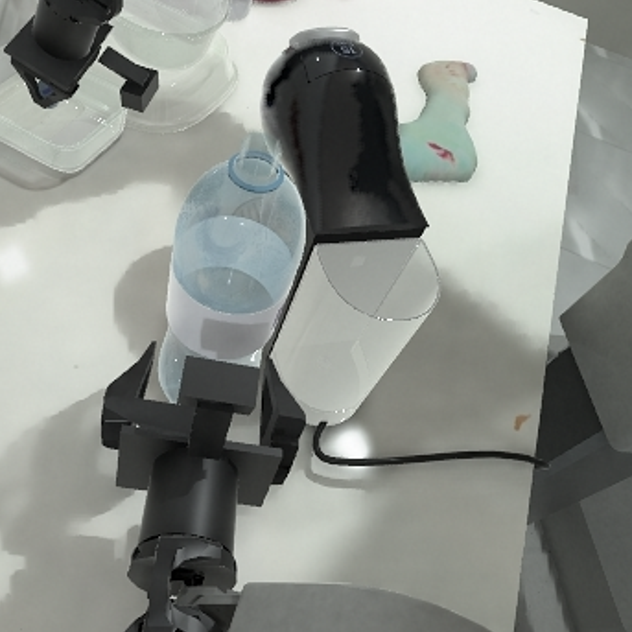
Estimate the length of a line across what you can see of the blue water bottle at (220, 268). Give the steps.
Real size ≈ 7.9 cm
Edges: (171, 262), (294, 277)
Size in pixels = sqrt((294 - 171)^2 + (277 - 262)^2) = 124 px
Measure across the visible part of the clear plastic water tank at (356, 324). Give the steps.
Real size ≈ 8.9 cm
Edges: (300, 282), (396, 355)
Size in pixels = sqrt((396 - 300)^2 + (355 - 282)^2) = 121 px
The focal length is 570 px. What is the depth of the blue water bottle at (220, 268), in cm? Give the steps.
Distance from the camera = focal length * real size / size in pixels = 570 * 7.9 / 124 = 36.3 cm
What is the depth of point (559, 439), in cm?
68.4
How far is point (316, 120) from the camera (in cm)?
42.3
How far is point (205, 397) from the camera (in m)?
0.31
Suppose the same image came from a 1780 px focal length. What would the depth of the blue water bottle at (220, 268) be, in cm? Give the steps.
Distance from the camera = focal length * real size / size in pixels = 1780 * 7.9 / 124 = 113.4 cm
